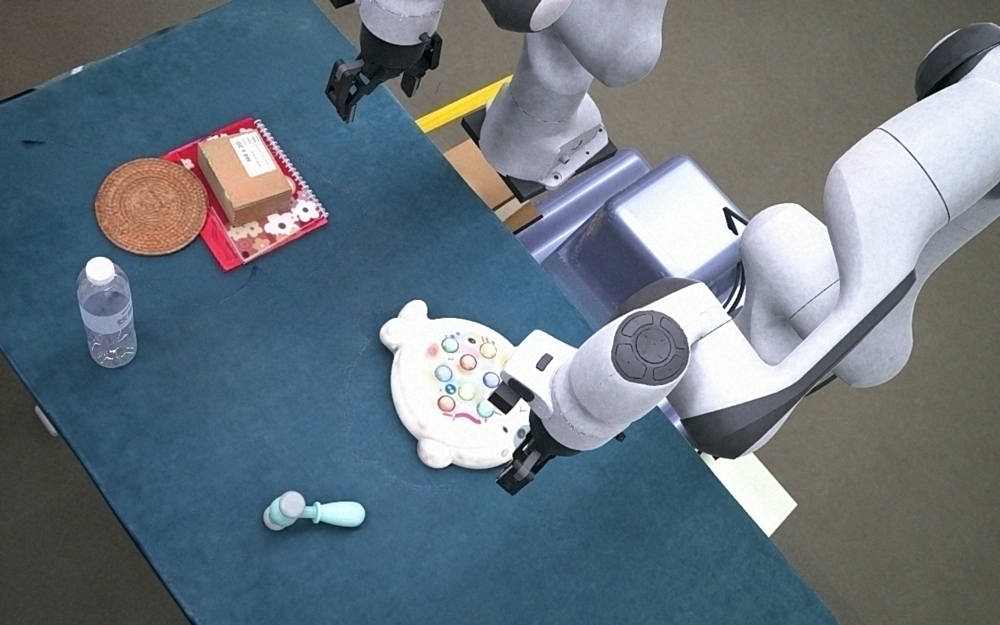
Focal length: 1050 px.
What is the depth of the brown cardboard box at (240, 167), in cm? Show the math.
True span ≈ 12.9 cm
Edge pixels: (223, 136), (267, 216)
Span in the image = √((267 - 223)² + (216 - 136)²) = 91 px
Depth = focal length × true span / span in the image = 1050 × 12.9 / 91 = 148.8 cm
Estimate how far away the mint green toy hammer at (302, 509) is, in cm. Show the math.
True span ≈ 12.5 cm
Edge pixels: (264, 511), (362, 506)
Span in the image = √((362 - 264)² + (511 - 506)²) = 98 px
Depth = focal length × true span / span in the image = 1050 × 12.5 / 98 = 133.9 cm
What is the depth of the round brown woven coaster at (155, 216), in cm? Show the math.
True span ≈ 15.3 cm
Edge pixels: (95, 206), (207, 206)
Span in the image = 207 - 95 = 112 px
Depth = focal length × true span / span in the image = 1050 × 15.3 / 112 = 143.4 cm
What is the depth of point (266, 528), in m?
1.351
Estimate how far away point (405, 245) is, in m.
1.584
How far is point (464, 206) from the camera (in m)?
1.640
